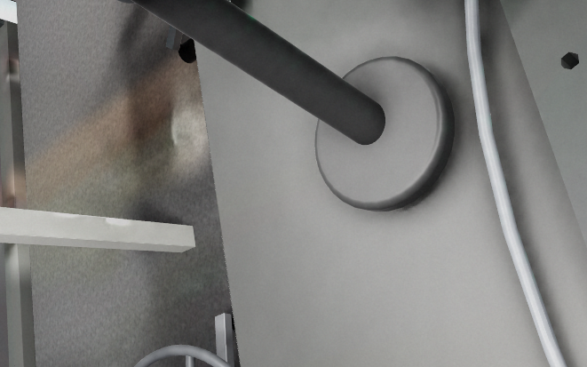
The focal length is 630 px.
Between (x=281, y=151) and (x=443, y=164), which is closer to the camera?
(x=443, y=164)

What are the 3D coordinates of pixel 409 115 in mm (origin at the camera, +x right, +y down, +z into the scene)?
(39, -23, 211)

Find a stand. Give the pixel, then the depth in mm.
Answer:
(401, 122), 213 mm

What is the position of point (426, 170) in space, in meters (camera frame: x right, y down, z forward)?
(0.044, -0.004, 0.204)

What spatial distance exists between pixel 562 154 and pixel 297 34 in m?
0.130

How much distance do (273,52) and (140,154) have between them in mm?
1791

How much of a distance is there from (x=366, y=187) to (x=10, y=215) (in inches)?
50.35

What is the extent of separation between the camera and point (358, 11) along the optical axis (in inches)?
9.82

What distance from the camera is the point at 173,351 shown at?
4.140 ft

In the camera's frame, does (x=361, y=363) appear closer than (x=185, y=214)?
Yes

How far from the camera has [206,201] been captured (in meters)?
1.704

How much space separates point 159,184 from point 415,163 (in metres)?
1.697

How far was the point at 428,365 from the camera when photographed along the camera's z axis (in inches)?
8.26

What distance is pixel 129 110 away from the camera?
1993 millimetres

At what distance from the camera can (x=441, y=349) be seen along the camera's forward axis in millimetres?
208

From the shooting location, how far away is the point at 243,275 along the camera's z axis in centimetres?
26.8

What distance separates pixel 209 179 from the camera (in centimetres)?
170.7

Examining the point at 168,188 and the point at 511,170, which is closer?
the point at 511,170
